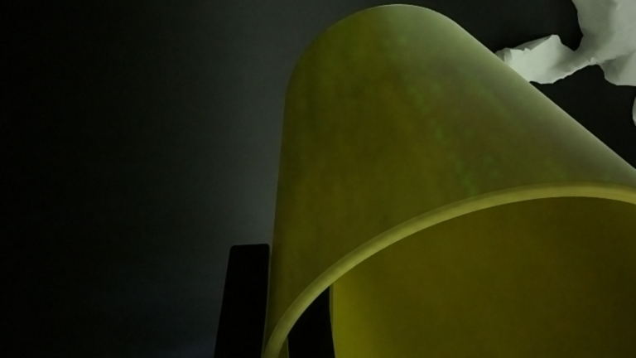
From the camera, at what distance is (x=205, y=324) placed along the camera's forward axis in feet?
1.333

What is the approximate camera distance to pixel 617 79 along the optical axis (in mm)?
284

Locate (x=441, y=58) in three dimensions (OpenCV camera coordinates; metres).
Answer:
(0.024, -0.023, 0.114)

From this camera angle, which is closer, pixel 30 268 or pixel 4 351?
pixel 30 268

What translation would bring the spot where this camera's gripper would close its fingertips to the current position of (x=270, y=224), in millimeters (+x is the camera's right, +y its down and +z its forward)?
(-22, 6, 237)

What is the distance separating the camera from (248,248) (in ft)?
0.350

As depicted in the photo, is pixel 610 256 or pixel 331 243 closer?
pixel 331 243

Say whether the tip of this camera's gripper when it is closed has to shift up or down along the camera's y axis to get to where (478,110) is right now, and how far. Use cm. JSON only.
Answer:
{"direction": "up", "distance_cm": 3.2}

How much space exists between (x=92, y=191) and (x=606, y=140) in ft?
0.963

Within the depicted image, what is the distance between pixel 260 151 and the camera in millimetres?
313

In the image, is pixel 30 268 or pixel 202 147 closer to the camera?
pixel 202 147

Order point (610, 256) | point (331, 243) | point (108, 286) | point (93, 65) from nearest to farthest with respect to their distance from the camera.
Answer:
point (331, 243), point (610, 256), point (93, 65), point (108, 286)

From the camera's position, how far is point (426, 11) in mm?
143

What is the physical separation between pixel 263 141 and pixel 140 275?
0.125m

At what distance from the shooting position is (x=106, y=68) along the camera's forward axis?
26.8 cm

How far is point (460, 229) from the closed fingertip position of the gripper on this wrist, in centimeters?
6.5

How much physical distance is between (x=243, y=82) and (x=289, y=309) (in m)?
0.211

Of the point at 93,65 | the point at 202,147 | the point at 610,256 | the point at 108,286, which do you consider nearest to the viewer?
the point at 610,256

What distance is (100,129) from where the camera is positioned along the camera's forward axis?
289 mm

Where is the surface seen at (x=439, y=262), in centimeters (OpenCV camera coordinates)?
(3.2, 2.2, 15.7)

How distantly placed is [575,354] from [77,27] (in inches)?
8.93

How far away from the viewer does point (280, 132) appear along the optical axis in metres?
0.307

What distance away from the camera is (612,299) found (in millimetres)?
123

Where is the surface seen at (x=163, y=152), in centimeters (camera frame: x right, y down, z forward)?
(-7.9, -1.4, 30.4)

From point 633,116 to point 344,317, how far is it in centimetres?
26.9

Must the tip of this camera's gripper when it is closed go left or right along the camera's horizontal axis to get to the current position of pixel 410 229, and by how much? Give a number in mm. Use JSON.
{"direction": "right", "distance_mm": 19}
